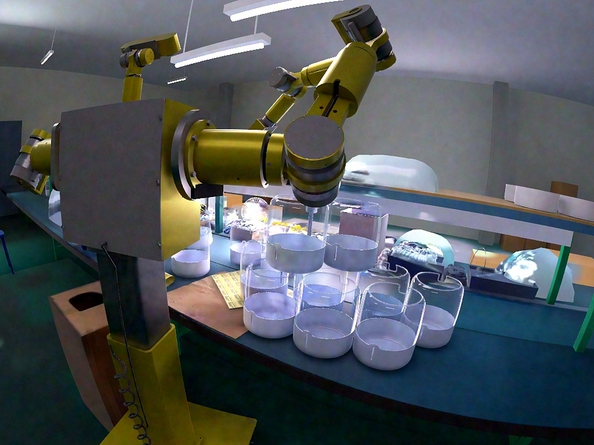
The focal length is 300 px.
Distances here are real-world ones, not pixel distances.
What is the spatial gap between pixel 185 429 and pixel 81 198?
74.8 centimetres

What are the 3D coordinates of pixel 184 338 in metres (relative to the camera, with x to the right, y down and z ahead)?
(-0.794, 0.818, 1.889)

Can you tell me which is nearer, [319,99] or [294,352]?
[319,99]

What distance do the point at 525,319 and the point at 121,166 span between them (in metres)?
1.429

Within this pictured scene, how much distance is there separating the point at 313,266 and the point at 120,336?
21.37 inches

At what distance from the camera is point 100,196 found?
1.622 ft

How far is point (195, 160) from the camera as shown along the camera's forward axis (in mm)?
481

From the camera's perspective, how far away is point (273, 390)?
1.496 metres

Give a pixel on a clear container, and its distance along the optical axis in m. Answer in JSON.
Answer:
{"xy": [315, 336], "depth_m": 0.729}

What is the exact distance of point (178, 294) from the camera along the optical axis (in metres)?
1.027

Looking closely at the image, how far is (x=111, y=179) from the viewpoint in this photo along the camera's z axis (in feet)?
1.584

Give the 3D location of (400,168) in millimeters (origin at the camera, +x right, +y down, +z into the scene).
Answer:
(357, -187, 969)

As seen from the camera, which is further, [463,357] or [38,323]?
[38,323]

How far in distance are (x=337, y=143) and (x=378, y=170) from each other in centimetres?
60.8

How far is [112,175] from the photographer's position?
1.578 ft

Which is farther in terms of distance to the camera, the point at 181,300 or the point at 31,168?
the point at 181,300

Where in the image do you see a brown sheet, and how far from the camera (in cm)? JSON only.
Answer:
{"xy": [205, 302], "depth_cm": 99.2}

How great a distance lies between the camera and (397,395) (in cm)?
60.2

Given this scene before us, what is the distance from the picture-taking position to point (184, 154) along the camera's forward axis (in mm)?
463
